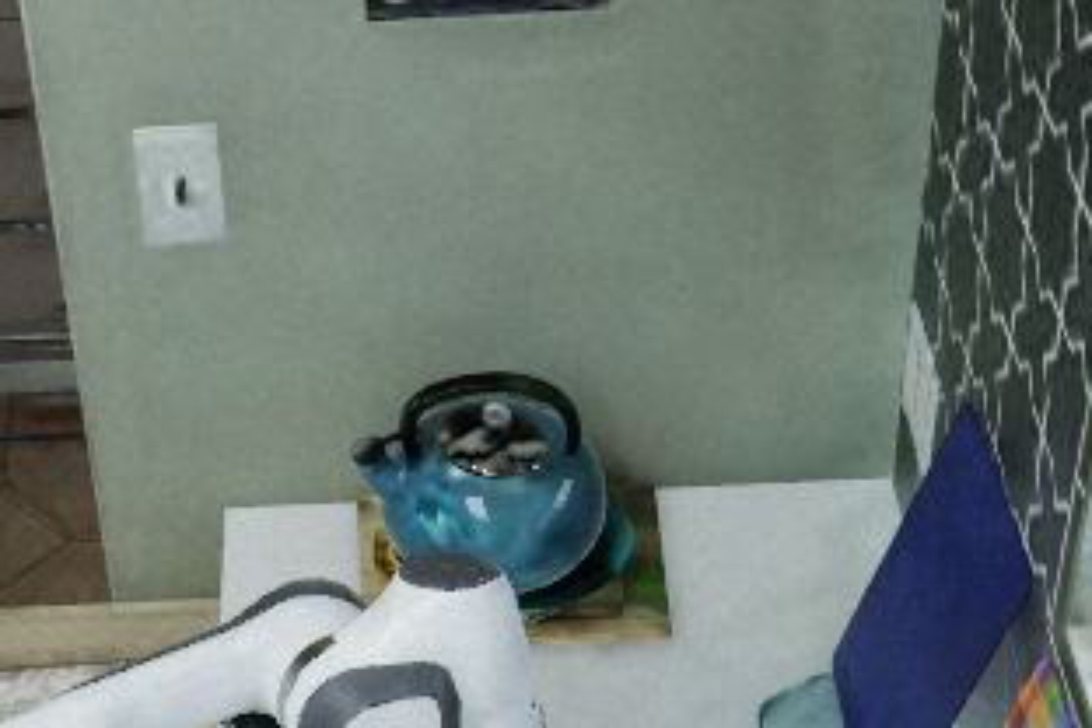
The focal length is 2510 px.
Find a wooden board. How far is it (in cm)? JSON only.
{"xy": [649, 610], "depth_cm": 229.9}
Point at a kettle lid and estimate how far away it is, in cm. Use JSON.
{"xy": [474, 428], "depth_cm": 226.6}
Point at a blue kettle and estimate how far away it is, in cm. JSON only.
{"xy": [414, 498], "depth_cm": 225.4}
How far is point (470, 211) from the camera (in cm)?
223.6
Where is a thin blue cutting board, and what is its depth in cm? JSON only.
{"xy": [901, 617], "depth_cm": 210.1}
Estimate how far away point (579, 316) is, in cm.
231.2
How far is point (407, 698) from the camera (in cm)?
167.1
